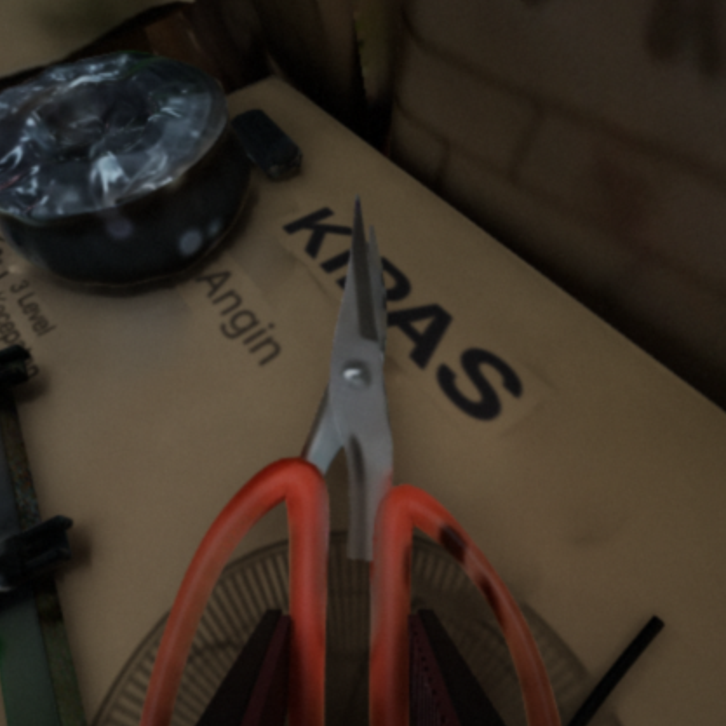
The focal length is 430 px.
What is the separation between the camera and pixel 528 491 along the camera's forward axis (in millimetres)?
195

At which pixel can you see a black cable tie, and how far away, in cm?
(655, 627), 16.7 cm

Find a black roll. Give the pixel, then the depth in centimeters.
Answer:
[122,143], 23.1 centimeters

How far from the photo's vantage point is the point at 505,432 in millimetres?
208

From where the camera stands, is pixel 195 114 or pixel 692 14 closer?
pixel 692 14

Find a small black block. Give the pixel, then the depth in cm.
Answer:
[260, 147], 28.0 cm

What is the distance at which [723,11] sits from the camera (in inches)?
6.05

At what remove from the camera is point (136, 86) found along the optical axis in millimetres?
238

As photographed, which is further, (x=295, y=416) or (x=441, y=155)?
(x=441, y=155)

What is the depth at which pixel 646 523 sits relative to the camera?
19.0cm

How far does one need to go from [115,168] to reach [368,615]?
231 mm

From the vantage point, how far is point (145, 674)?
155 mm

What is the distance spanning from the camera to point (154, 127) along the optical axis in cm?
22.0

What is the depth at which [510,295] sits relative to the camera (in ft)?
0.82

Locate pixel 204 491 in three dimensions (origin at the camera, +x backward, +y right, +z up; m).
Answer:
(-0.189, -0.071, -0.058)

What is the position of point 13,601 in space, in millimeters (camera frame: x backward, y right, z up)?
(-152, -130, -89)

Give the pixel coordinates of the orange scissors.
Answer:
(361,397)

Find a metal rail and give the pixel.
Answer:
(18, 589)

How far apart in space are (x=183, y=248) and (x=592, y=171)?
20.8cm

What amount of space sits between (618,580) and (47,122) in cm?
35.1

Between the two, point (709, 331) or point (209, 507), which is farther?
point (709, 331)

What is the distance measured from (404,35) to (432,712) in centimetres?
29.5
